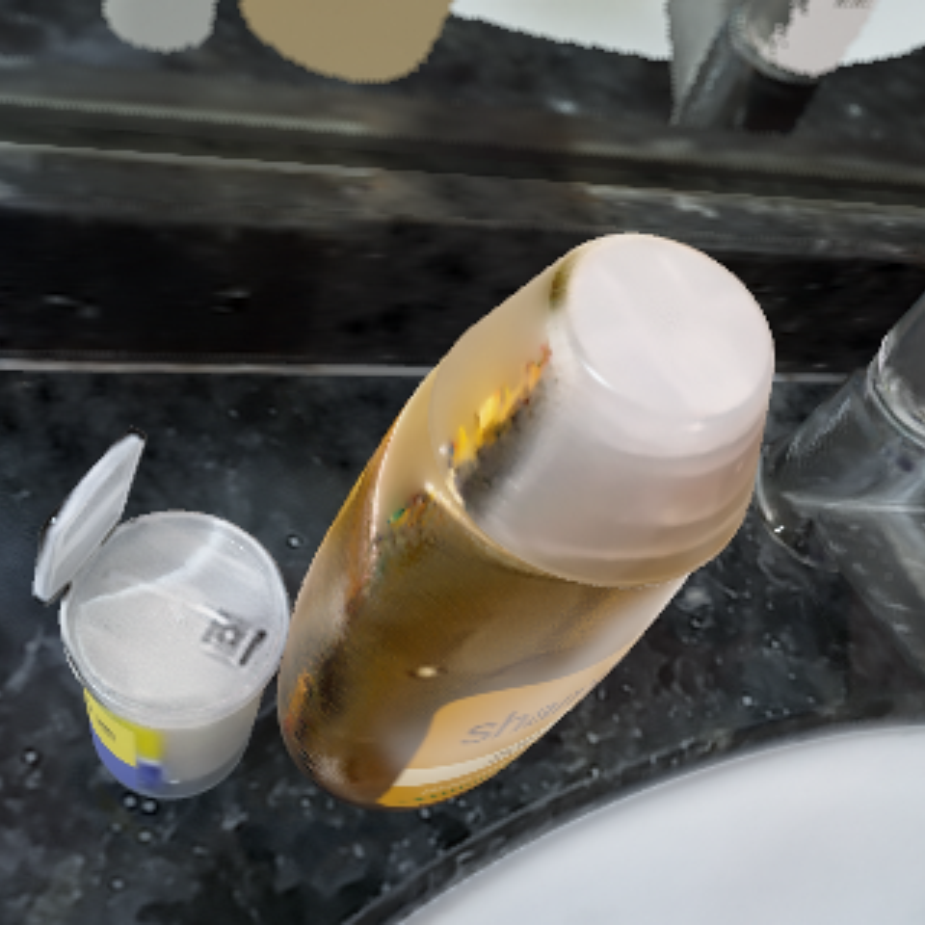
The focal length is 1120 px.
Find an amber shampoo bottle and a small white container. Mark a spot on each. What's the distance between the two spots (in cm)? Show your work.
Amber shampoo bottle: at (394, 663), depth ≈ 15.7 cm
Small white container: at (174, 585), depth ≈ 18.4 cm
Offset in the image plane ≈ 4.0 cm
Depth offset = 18.4 - 15.7 = 2.7 cm
Straight-line distance = sqrt(offset in the image plane^2 + depth offset^2) = sqrt(4.0^2 + 2.7^2) = 4.8 cm
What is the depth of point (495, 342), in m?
0.131
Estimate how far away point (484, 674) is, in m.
0.155
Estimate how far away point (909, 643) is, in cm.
24.3
